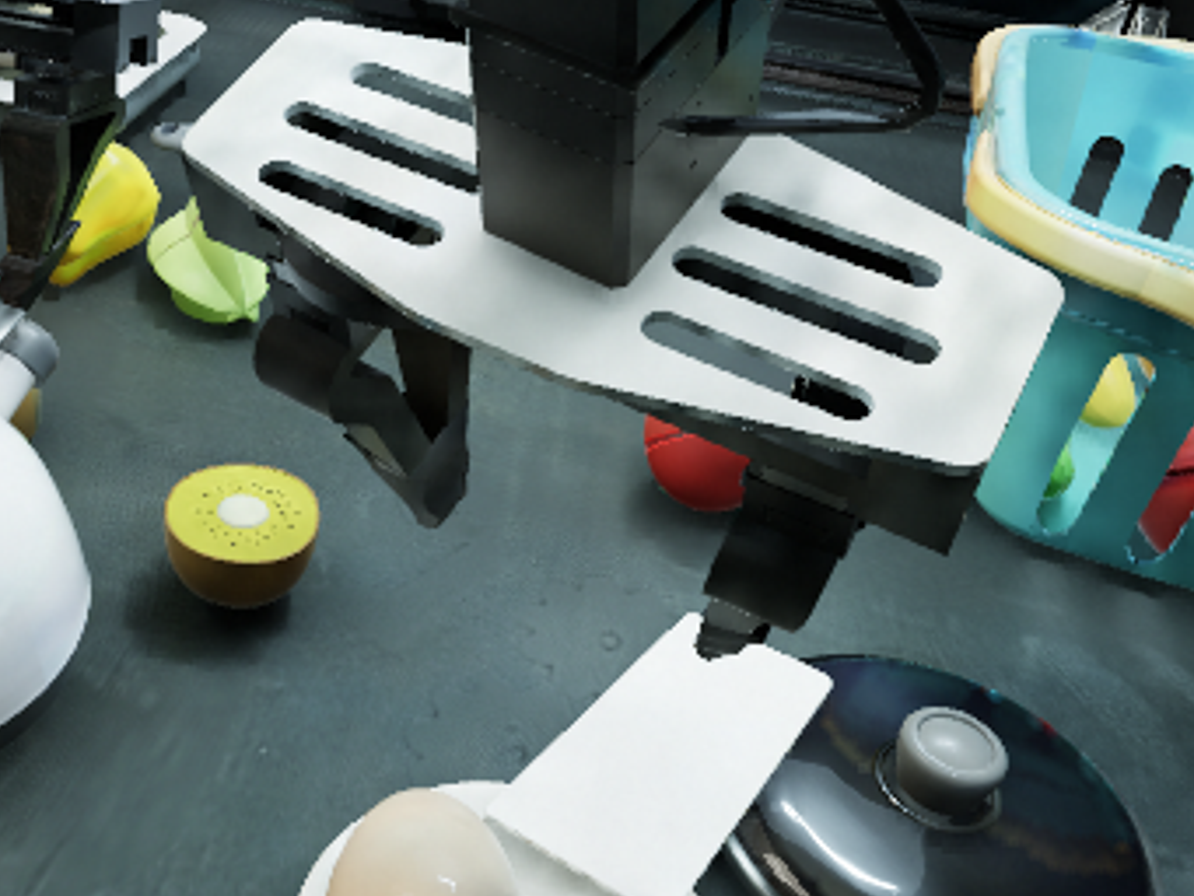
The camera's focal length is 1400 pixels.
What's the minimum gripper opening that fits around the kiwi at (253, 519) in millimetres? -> about 44 millimetres
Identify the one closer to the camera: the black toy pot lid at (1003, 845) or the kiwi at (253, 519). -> the black toy pot lid
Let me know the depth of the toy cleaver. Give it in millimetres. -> about 358 millimetres
